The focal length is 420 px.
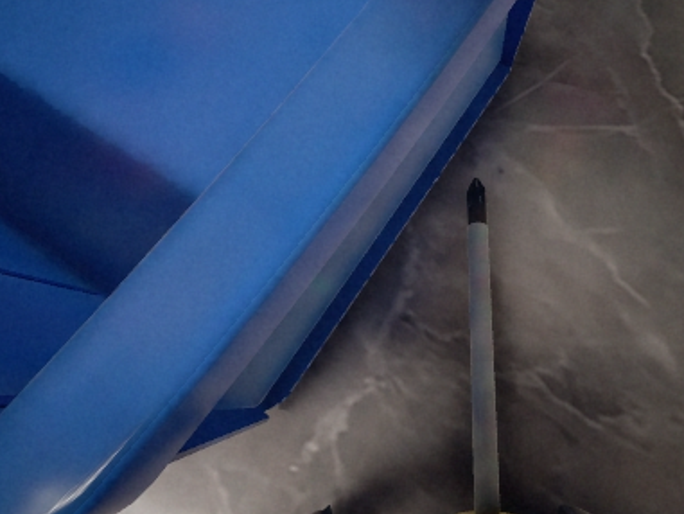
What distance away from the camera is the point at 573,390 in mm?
85

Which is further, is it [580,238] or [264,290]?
[580,238]

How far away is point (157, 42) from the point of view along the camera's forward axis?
136 mm

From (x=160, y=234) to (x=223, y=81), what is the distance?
0.046 meters

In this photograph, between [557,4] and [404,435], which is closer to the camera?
[404,435]

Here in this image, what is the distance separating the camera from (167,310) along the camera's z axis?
0.144ft

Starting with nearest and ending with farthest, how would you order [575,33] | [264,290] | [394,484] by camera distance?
1. [264,290]
2. [394,484]
3. [575,33]

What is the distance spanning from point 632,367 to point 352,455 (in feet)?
0.218

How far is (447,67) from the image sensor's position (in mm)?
49

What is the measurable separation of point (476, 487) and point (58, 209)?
0.397 feet

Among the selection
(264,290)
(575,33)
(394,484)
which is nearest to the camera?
(264,290)

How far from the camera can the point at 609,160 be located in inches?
3.87

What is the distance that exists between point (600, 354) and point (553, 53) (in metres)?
0.086

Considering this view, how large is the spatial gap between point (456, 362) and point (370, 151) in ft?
0.211

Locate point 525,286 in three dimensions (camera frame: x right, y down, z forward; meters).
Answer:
(0.045, 0.007, 0.094)

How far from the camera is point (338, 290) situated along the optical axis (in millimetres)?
97

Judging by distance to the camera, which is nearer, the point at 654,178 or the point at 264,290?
the point at 264,290

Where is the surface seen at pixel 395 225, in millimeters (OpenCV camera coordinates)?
(14, -8, 102)

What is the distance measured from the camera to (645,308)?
86 millimetres

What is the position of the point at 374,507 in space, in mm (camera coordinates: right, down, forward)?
(8, 54, 88)

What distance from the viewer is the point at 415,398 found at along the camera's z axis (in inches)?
3.65

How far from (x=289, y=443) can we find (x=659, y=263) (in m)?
0.097

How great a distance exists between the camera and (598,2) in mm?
113
